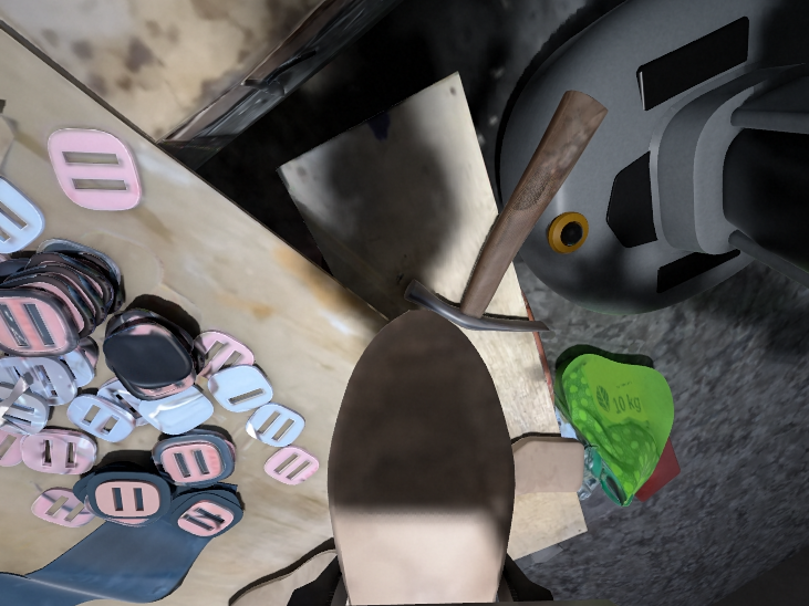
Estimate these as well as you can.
Lateral offset, tool tip to the light blue buckle @ (21, 209)?
Answer:
23.6 centimeters left
What vertical offset, in the gripper frame, lies between the light blue buckle @ (21, 209) and the gripper's approach axis?
Answer:
15.8 centimeters up
What is the forward (approach-axis) distance from the jaw tips to the light blue buckle @ (21, 209)?
Answer:
6.1 centimeters
